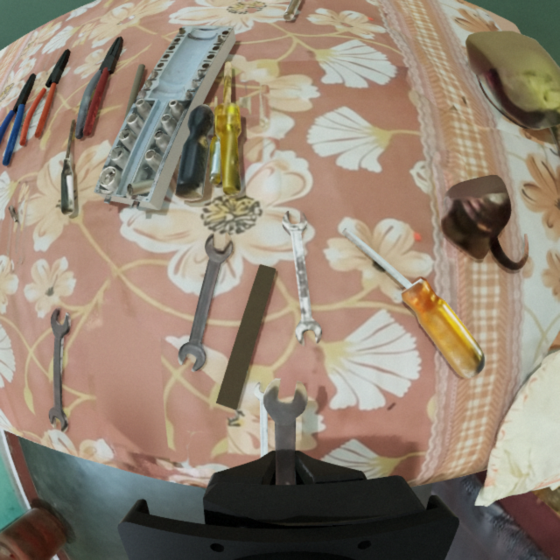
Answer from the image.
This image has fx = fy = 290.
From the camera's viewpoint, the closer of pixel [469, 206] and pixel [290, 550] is pixel [290, 550].
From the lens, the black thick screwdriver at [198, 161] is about 20.2 centimeters away.
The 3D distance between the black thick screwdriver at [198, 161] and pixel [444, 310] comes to 21.3 centimeters.
